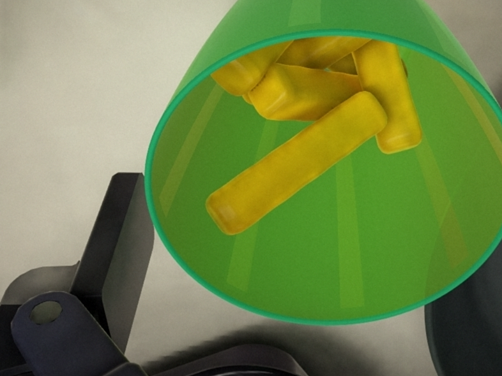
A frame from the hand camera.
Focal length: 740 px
> Along whichever side is longest, how long is the toy chip at pixel (343, 126)?
A: 15 millimeters
B: 27 millimeters
C: 50 millimeters
C
> The toy chip at pixel (343, 126) — how wide is it in reality?
11 millimeters
